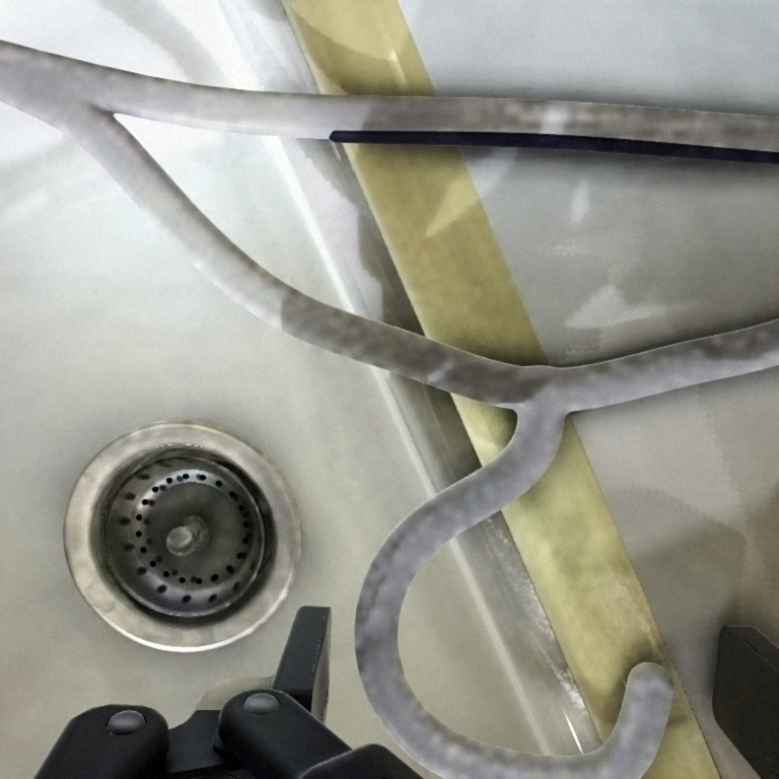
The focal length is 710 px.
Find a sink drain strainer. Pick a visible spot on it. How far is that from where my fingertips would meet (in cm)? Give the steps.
Where the fingertips would meet: pixel (512, 633), depth ≈ 16.5 cm
Sink drain strainer: pixel (165, 555), depth ≈ 36.1 cm
Forward = object depth - fingertip depth = 36.1 - 16.5 = 19.6 cm
Right of the fingertips ≈ -14.2 cm
Down from the fingertips ≈ 2.8 cm
Total distance = sqrt(forward^2 + right^2 + down^2) = sqrt(19.6^2 + (-14.2)^2 + 2.8^2) = 24.4 cm
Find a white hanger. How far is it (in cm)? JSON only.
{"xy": [68, 105], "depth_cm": 13.6}
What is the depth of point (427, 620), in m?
0.335
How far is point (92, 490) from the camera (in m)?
0.338
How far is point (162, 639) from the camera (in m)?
0.345
